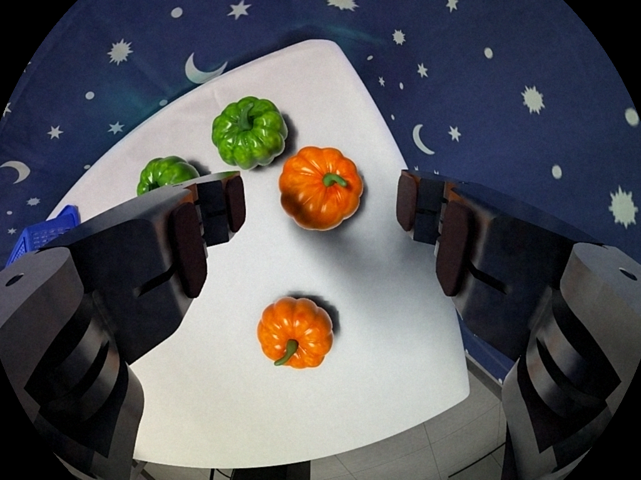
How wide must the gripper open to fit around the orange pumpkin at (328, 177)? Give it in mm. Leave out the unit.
80
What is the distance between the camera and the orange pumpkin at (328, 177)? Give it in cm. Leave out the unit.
19.8
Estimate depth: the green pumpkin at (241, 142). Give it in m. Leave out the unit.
0.205
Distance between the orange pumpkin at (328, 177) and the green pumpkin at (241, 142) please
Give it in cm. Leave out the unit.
9.2
